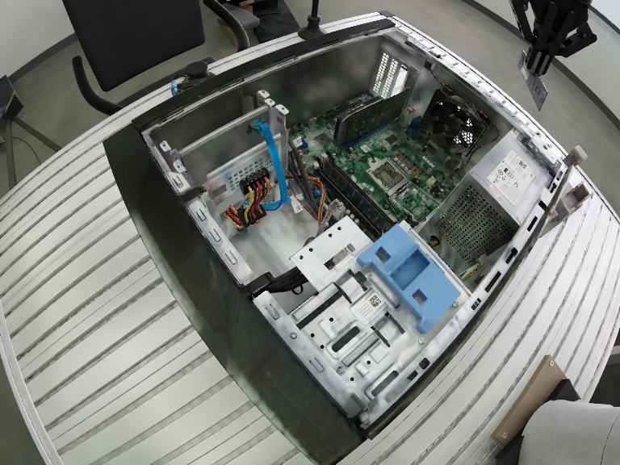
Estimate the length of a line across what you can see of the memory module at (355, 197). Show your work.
Physical span ≈ 13.2 cm
Opposite edges: (321, 163), (387, 229)
Span in the image = sqrt((387 - 321)^2 + (229 - 163)^2) = 93 px
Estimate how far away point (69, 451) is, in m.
0.262
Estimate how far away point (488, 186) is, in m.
0.287
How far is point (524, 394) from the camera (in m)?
0.334
